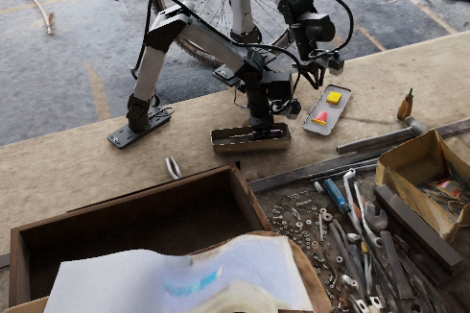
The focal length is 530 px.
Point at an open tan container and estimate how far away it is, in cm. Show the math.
Pixel: (400, 172)
Edges: (415, 210), (459, 157)
Span in the image = sqrt((459 - 415)^2 + (210 - 157)^2) = 69 px
Real span: about 18.5 cm
Distance from the camera = focal length * real span / span in the image = 530 * 18.5 / 69 = 142.1 cm
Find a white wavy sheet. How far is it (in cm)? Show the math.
Pixel: (220, 289)
Edges: (47, 302), (301, 276)
Span in the image = sqrt((301 - 47)^2 + (302 - 276)^2) = 255 px
Real span: about 45.0 cm
Distance from the camera = focal length * real span / span in the image = 530 * 45.0 / 255 = 93.5 cm
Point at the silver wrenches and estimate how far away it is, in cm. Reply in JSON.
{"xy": [348, 176], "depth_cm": 141.8}
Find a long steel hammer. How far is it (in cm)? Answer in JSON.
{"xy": [416, 131], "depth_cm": 152.0}
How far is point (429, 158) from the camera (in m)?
1.47
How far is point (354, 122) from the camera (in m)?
1.60
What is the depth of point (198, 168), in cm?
149.0
